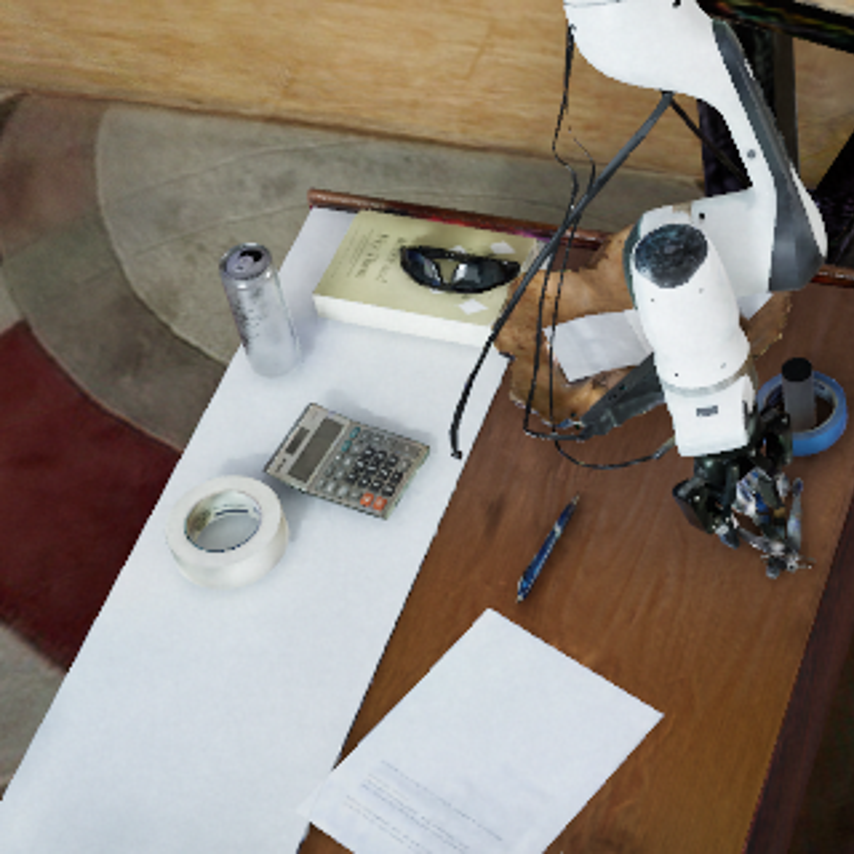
### What width must the gripper clear to close on the white tape roll @ x=188, y=521?
Roughly 12 cm

### Exceeds 3 cm in width: the silver can @ x=252, y=302?
Yes

### Sanity check: how long is the grey calculator @ x=334, y=473 really?
Roughly 14 cm

### Compute the depth of the beige paperback book @ x=358, y=292 in camera coordinates.
Roughly 271 cm

